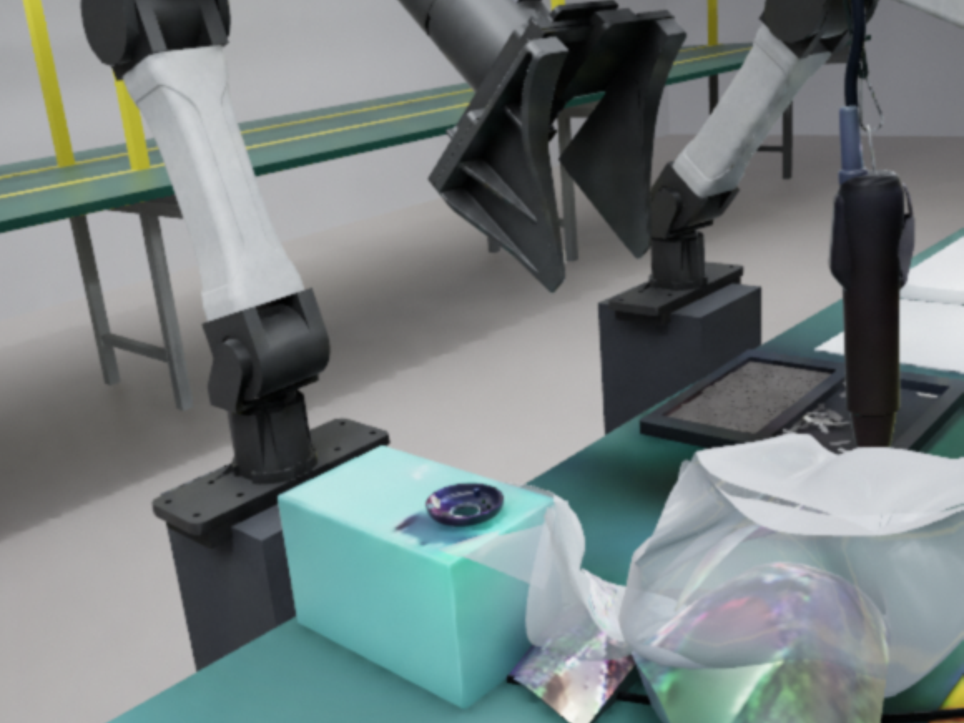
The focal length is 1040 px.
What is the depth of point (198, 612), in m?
0.874
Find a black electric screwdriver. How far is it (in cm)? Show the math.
Position in the image: (873, 321)
Edge pixels: (833, 202), (912, 206)
Span in the image = sqrt((912 - 833)^2 + (206 - 202)^2) = 79 px
Real span ≈ 4.5 cm
Depth = focal length * real span / span in the image = 1040 * 4.5 / 79 = 59.2 cm
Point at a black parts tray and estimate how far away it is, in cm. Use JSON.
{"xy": [659, 427], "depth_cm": 85.4}
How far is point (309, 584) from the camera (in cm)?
62.4
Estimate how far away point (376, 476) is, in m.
0.634
